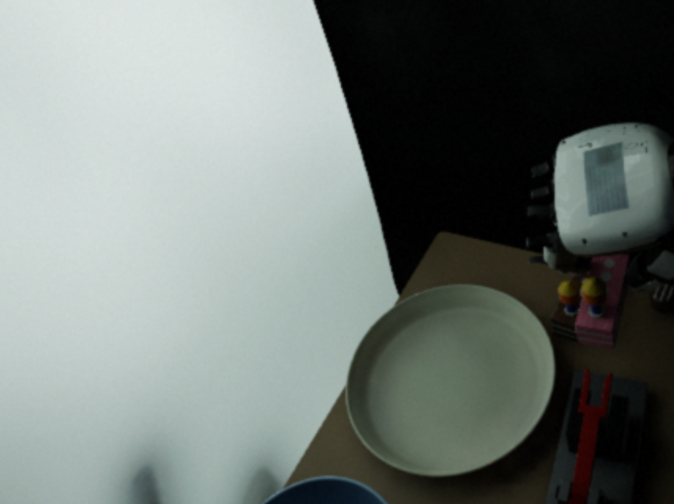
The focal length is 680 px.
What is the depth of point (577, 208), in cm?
48.7
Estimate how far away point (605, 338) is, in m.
0.56
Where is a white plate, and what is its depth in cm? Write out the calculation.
Position in the image: (415, 365)
Edges: (375, 455), (525, 306)
Apparent size = √((525 - 375)² + (455 - 306)²) = 211 px
True size ≈ 19.8 cm
Depth = focal length · true size / apparent size = 680 · 19.8 / 211 = 63.8 cm
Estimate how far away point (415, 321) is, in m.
0.71
